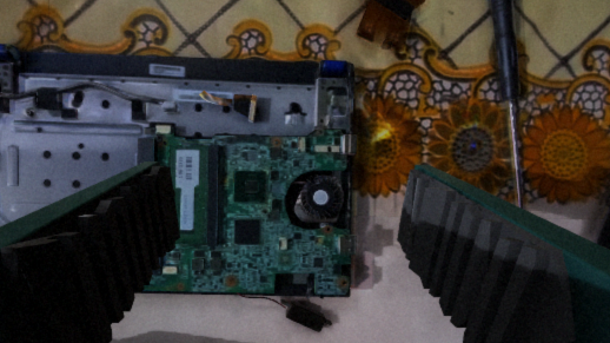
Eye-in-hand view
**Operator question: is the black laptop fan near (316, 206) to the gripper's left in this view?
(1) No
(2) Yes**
(1)

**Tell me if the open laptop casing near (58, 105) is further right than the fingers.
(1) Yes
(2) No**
(2)

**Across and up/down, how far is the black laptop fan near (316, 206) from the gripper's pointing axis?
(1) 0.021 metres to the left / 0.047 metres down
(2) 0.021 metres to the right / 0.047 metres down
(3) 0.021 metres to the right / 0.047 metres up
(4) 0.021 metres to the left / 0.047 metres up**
(2)

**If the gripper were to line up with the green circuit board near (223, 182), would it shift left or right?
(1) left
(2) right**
(1)

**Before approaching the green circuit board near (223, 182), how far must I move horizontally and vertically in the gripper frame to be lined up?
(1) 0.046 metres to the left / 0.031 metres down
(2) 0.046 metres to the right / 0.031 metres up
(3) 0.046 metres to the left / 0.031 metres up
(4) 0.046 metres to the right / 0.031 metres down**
(1)

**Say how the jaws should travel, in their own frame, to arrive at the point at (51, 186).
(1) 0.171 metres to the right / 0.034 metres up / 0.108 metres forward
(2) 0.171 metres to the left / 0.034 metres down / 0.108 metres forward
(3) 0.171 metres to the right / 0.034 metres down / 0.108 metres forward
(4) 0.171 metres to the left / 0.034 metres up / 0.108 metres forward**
(2)

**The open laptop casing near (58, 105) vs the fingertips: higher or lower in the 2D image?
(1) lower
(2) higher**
(2)

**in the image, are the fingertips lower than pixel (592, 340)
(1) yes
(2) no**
(2)

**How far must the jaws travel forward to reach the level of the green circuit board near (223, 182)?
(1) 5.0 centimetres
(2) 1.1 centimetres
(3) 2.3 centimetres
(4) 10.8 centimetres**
(4)

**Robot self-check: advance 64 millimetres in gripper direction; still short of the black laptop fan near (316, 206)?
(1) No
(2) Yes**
(2)

